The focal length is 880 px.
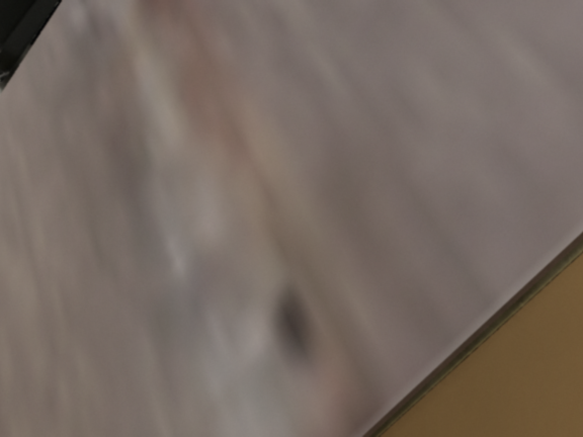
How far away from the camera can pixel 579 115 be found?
443 mm

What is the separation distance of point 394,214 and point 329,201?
56 millimetres

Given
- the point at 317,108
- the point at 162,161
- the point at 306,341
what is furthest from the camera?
the point at 162,161

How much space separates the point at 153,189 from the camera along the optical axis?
705mm

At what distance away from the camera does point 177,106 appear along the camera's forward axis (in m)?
0.713

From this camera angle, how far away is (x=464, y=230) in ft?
1.558

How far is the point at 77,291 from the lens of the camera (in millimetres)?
745

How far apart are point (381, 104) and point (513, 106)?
0.098 meters

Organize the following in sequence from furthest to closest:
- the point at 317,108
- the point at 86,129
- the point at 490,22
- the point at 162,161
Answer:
the point at 86,129 > the point at 162,161 > the point at 317,108 > the point at 490,22

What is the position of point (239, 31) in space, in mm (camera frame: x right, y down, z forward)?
(-40, -145, 679)

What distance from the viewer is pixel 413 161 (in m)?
0.515

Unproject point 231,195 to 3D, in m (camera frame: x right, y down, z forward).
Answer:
(-0.043, -0.016, 0.630)

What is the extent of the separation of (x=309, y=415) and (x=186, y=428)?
4.51 inches

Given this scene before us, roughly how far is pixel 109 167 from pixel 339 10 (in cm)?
27.0

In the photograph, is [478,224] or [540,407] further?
[478,224]

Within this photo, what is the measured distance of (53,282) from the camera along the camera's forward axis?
779 mm

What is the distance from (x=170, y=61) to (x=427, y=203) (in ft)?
1.069

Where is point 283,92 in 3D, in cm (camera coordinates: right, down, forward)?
(-0.5, -8.9, 61.9)

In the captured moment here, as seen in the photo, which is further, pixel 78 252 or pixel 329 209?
pixel 78 252

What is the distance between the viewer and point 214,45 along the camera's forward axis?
699 millimetres

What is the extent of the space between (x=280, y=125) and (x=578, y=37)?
222 millimetres

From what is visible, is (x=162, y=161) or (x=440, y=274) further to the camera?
(x=162, y=161)

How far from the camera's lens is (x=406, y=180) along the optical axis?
0.514 metres
